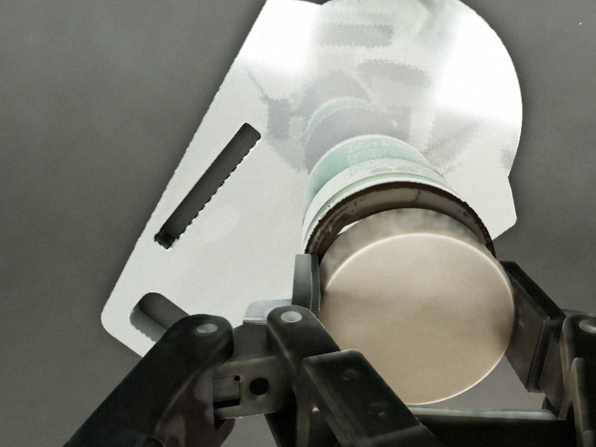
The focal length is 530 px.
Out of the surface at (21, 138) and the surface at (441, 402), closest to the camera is the surface at (21, 138).
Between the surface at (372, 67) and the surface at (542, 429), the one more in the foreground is the surface at (542, 429).
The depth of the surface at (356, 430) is 0.080 meters.
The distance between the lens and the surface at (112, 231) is 0.329 meters.
